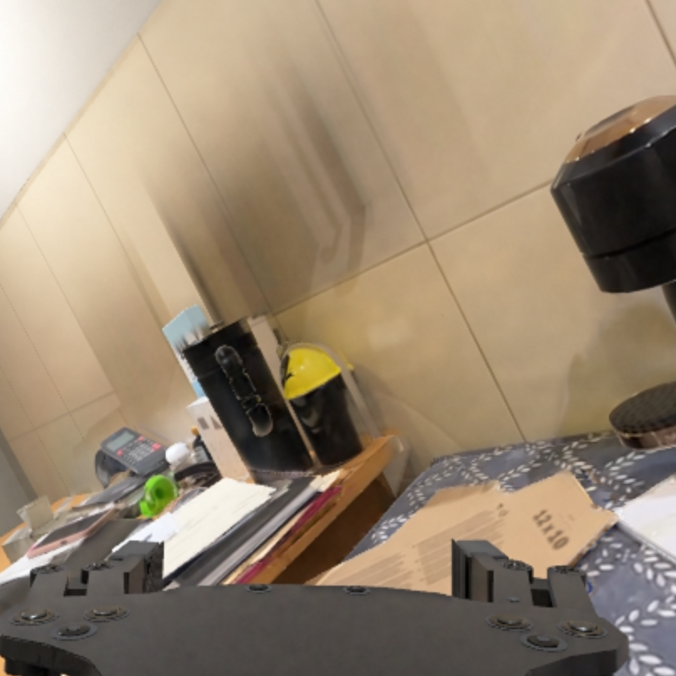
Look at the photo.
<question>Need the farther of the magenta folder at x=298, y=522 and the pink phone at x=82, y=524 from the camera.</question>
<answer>The pink phone.</answer>
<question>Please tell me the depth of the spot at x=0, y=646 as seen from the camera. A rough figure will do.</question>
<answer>9 cm.</answer>
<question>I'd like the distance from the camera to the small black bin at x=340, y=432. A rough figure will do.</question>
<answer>87 cm.</answer>
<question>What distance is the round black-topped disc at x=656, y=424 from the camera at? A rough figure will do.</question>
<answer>56 cm.</answer>
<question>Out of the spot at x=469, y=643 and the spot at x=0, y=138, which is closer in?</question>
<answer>The spot at x=469, y=643.</answer>
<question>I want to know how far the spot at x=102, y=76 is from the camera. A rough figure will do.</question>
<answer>102 cm.</answer>
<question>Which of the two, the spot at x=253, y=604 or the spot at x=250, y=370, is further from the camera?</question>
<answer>The spot at x=250, y=370.</answer>
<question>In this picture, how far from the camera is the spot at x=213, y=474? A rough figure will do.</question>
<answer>116 cm.</answer>
